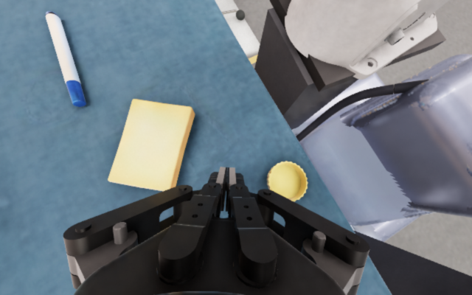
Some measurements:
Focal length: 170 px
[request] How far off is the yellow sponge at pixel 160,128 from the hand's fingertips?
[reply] 102 millimeters
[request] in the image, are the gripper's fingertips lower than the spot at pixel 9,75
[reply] yes
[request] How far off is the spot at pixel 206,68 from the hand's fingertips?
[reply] 170 millimeters
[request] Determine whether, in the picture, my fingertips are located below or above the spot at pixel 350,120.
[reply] below
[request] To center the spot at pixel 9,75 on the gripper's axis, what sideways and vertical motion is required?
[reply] left: 293 millimeters, up: 104 millimeters
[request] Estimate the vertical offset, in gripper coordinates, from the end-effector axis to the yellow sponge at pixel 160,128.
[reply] up: 40 millimeters
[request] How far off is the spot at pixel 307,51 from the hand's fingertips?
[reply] 208 millimeters
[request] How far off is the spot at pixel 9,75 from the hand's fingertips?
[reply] 328 millimeters
